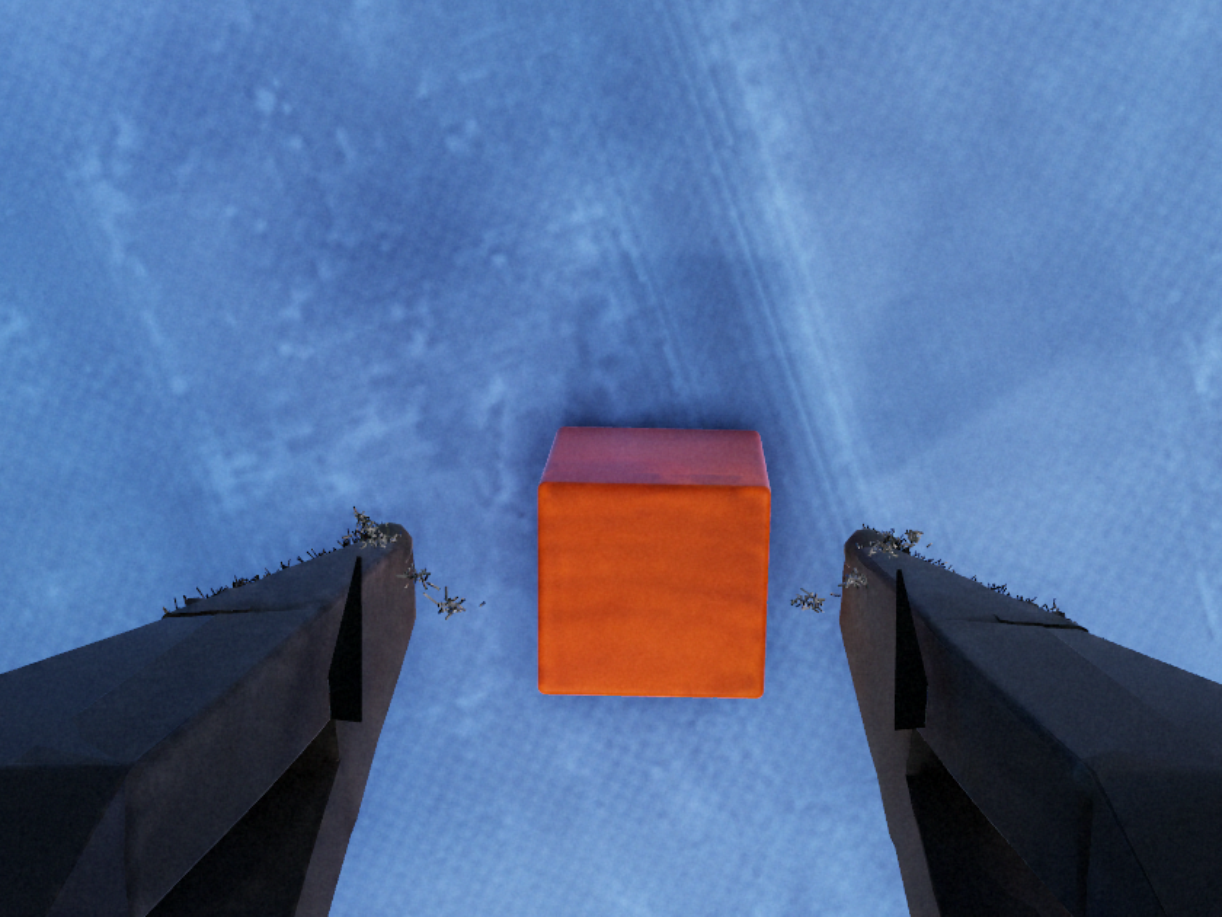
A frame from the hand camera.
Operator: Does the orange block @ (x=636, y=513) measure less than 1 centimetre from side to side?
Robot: no
